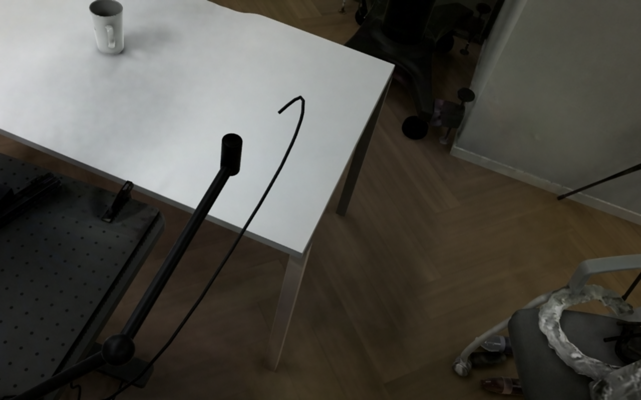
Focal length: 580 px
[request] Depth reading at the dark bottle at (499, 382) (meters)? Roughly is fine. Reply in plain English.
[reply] Approximately 1.9 m.
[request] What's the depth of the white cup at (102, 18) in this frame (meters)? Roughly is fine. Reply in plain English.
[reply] Depth: 1.5 m.
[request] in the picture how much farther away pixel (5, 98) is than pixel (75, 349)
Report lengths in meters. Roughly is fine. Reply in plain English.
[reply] 0.4 m.
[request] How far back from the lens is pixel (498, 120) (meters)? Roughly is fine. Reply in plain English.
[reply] 2.5 m.
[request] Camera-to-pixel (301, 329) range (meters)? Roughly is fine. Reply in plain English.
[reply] I'd say 2.0 m.
